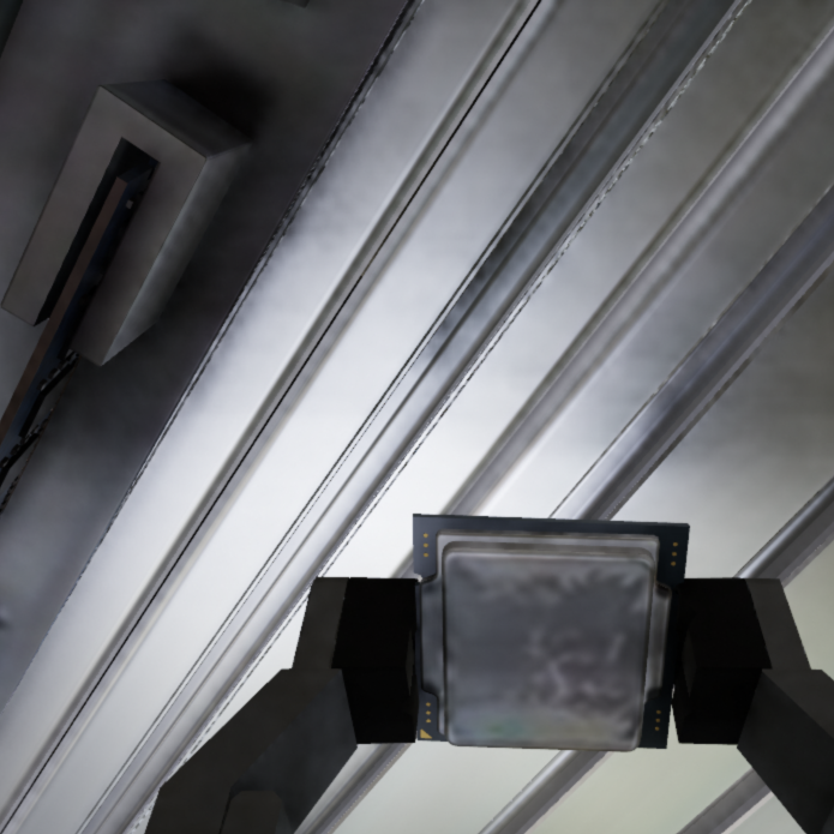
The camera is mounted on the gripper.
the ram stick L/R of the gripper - Left
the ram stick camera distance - 4.2 inches
